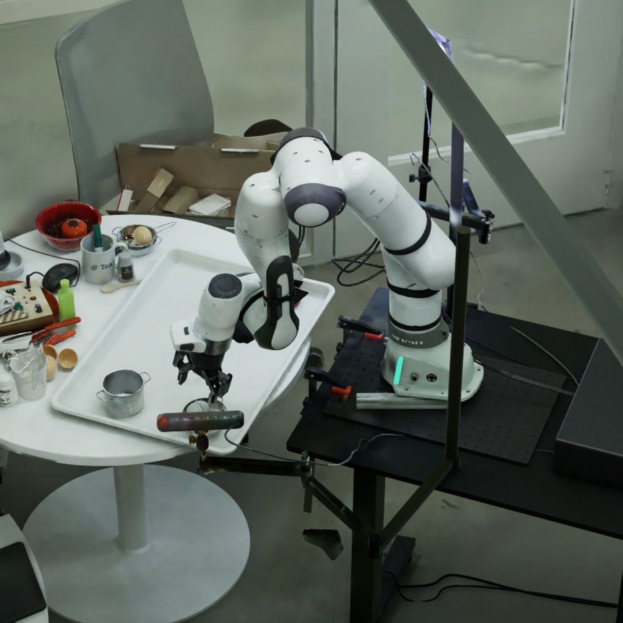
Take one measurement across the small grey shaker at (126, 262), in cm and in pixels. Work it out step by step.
Physical size ≈ 7.7 cm
Edges: (126, 251), (126, 282)
Apparent size = 282 - 251 = 31 px
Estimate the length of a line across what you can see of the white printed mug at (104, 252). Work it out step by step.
Physical size ≈ 12.1 cm
Edges: (104, 234), (104, 284)
Apparent size = 284 - 234 = 50 px
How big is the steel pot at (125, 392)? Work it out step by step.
Physical size ≈ 11.4 cm
Edges: (116, 417), (127, 368)
Apparent size = sqrt((127 - 116)^2 + (417 - 368)^2) = 50 px
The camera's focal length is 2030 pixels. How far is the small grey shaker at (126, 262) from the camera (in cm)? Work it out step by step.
Depth = focal length * physical size / apparent size = 2030 * 7.7 / 31 = 504.2 cm
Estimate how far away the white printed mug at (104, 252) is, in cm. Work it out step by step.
Depth = focal length * physical size / apparent size = 2030 * 12.1 / 50 = 491.3 cm
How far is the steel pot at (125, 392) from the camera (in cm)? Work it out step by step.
Depth = focal length * physical size / apparent size = 2030 * 11.4 / 50 = 462.8 cm
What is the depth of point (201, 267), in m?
4.999
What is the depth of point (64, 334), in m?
4.786
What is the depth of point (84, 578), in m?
5.166
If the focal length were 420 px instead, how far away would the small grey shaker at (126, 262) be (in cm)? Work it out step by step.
Depth = focal length * physical size / apparent size = 420 * 7.7 / 31 = 104.3 cm
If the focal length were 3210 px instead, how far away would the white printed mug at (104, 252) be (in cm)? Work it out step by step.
Depth = focal length * physical size / apparent size = 3210 * 12.1 / 50 = 776.8 cm
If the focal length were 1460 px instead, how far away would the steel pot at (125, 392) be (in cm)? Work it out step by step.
Depth = focal length * physical size / apparent size = 1460 * 11.4 / 50 = 332.9 cm
